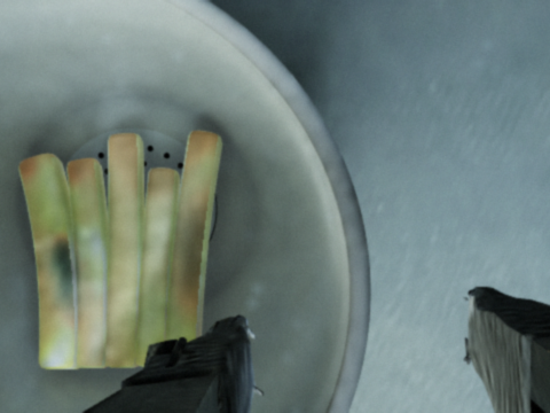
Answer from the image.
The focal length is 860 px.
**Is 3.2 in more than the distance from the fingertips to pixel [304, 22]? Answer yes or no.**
No

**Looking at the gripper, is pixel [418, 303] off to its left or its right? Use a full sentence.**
For alignment with pixel [418, 303], the direction of travel is right.

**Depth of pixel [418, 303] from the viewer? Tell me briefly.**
Pixel [418, 303] sits 10.5 in from the camera.

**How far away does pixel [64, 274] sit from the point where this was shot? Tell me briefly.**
Judging by eye, pixel [64, 274] is 9.2 in from the camera.

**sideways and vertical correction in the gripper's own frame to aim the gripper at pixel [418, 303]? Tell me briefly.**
Go 1.3 in to the right and 2.5 in down.

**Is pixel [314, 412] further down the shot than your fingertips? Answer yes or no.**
Yes.

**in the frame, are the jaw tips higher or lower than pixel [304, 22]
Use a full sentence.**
In the frame, the jaw tips appear lower than pixel [304, 22].

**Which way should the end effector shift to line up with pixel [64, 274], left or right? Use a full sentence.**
In the photo, pixel [64, 274] is found to the left of the gripper.

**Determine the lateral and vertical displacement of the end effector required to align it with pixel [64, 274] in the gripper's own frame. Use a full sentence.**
Move the gripper 2.8 in to the left and 1.5 in down.

